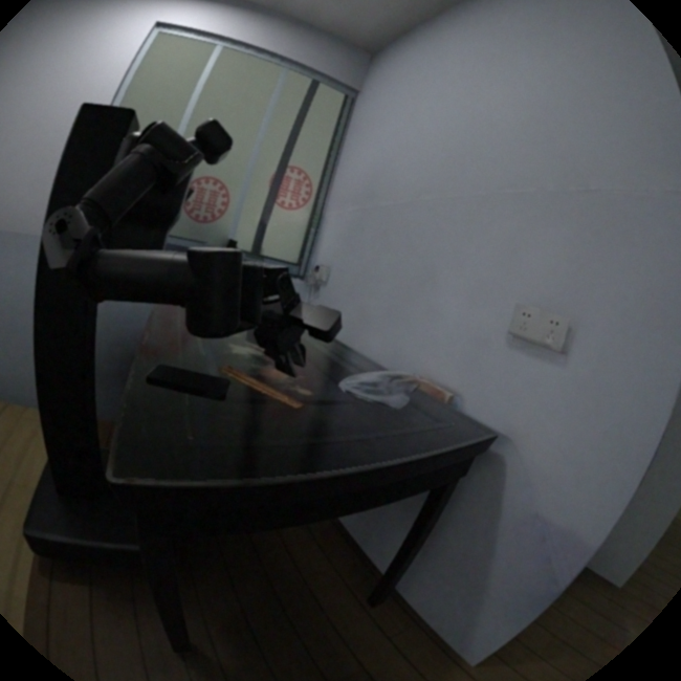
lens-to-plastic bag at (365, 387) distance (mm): 800
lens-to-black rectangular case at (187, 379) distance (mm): 558
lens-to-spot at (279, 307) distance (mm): 497
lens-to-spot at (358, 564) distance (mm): 1076
